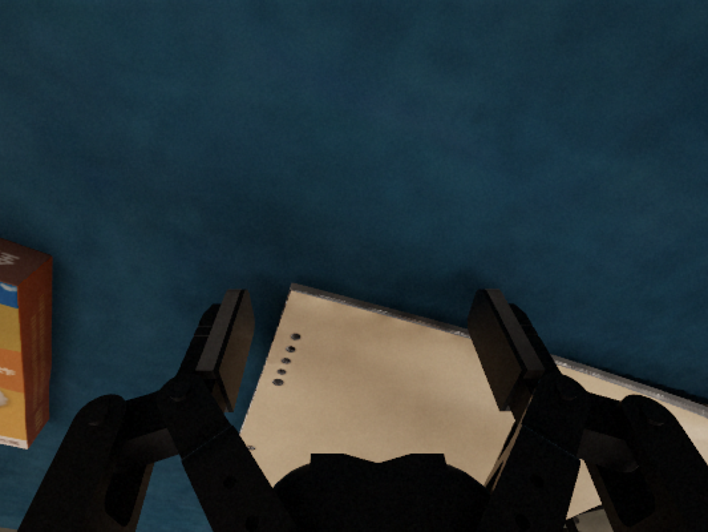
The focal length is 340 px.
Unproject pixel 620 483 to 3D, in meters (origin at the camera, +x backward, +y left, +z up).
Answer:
(-0.094, -0.070, -0.058)

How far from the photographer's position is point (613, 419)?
92mm

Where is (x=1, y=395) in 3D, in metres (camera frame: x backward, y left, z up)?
(-0.162, 0.176, -0.065)

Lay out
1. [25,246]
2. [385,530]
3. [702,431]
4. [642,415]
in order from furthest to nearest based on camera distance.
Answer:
[702,431]
[25,246]
[642,415]
[385,530]

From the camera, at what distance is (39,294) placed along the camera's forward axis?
5.40 inches

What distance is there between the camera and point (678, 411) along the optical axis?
0.18m

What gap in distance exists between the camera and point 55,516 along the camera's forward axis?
65 mm

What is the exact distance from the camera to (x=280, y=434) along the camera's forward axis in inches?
8.53

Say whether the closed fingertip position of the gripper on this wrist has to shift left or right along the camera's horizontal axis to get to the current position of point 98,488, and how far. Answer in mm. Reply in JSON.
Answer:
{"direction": "left", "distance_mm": 57}

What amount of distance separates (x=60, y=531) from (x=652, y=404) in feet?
0.44

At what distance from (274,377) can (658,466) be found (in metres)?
0.15

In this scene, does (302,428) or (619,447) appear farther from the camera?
(302,428)

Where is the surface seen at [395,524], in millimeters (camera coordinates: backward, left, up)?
(-68, -8, -51)

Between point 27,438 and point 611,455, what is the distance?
0.924ft

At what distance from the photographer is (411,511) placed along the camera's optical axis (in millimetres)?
70

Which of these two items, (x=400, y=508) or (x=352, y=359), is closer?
(x=400, y=508)

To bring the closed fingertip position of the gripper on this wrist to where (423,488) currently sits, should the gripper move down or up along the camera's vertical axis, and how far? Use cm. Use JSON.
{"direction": "down", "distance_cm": 3.5}

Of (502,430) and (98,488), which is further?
(502,430)

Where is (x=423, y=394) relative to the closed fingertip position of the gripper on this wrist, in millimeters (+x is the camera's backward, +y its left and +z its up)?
(-52, -35, -59)

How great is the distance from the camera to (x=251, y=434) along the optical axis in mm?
217

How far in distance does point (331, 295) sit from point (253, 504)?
91 millimetres

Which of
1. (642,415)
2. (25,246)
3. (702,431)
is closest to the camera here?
(642,415)

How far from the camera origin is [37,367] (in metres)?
0.16

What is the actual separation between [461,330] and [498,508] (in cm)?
10.1

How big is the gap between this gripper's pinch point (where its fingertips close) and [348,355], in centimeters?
4.6

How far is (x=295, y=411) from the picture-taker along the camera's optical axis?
0.656ft

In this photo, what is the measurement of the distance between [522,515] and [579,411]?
0.04 meters
